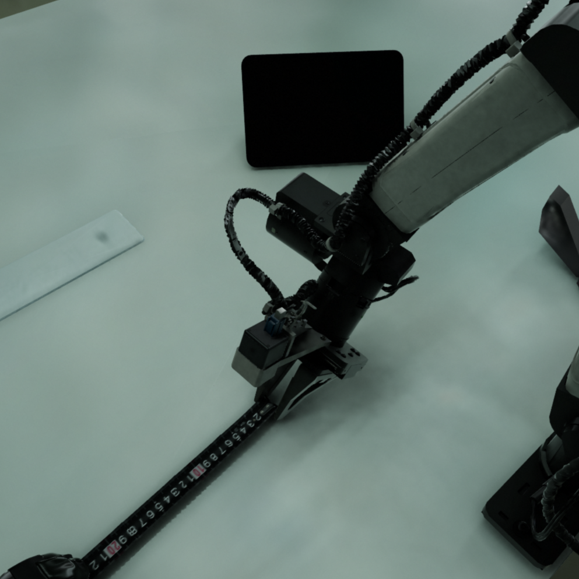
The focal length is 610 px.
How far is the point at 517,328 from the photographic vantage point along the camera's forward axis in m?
0.707

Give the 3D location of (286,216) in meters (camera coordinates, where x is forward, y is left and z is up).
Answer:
(0.564, 0.003, 0.068)

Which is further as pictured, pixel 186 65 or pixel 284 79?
pixel 186 65

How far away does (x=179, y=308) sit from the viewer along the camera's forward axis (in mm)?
709

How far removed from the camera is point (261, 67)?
2.734 ft

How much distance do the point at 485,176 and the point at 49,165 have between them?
650mm

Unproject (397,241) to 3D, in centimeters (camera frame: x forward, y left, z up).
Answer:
(49.2, -8.7, 3.8)

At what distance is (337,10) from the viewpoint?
114.6 cm

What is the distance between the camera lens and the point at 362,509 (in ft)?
1.877

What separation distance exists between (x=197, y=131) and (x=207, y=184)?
0.387 feet

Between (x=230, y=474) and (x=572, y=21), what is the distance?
0.466 meters

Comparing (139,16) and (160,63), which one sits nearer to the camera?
(160,63)

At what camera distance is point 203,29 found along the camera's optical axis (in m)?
1.089

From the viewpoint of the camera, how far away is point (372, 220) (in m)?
0.492

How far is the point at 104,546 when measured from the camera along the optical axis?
1.756 feet

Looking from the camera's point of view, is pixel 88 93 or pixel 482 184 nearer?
pixel 482 184

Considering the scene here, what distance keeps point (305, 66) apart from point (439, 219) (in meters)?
0.278
